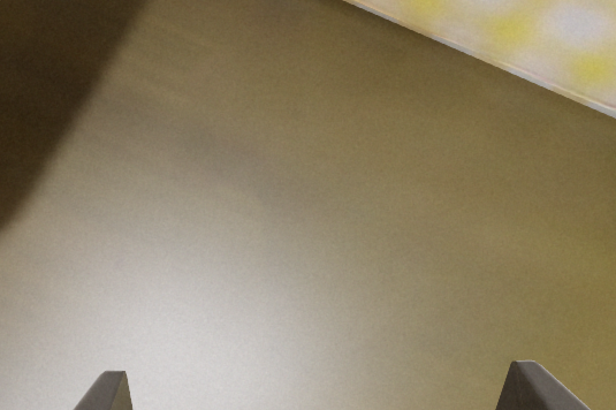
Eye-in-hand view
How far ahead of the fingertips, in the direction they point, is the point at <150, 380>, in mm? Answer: Something like 113mm.
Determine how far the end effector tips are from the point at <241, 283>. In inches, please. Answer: Looks like 7.5in.
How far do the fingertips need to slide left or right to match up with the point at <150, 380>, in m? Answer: Probably 0.050m left.
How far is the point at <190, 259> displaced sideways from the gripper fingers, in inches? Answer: Roughly 1.4in left for the point at <190, 259>.
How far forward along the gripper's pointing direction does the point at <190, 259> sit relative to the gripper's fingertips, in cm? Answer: 15.6cm along the approach axis.
